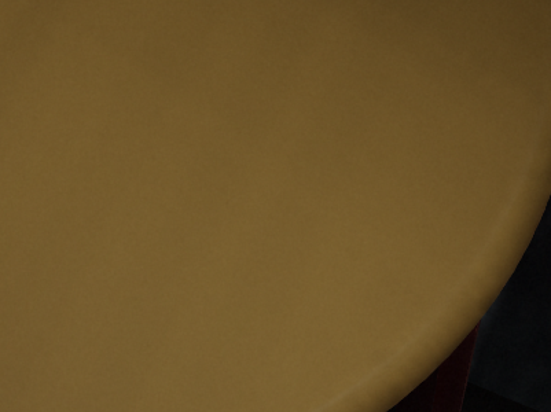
Q1. Is the camera closer to the surface at (448, 389) than to the surface at (540, 144)?
A1. no

Q2. Distance from the surface at (98, 387) to the surface at (0, 6)? I need it in inches.
A2. 4.6 inches

Q3. From where this photo was taken, how far away is the surface at (0, 6)? I need it in inches.
A3. 28.4 inches

Q4. Along the viewing direction, how far away is the surface at (98, 387)? I need it in inches.
A4. 26.3 inches

Q5. Please determine how far apart the surface at (448, 389) and the surface at (166, 224) are. I need it in inches.
A5. 12.8 inches

Q6. What is the distance between the camera and the surface at (166, 224)? I need it in inches.
A6. 27.3 inches

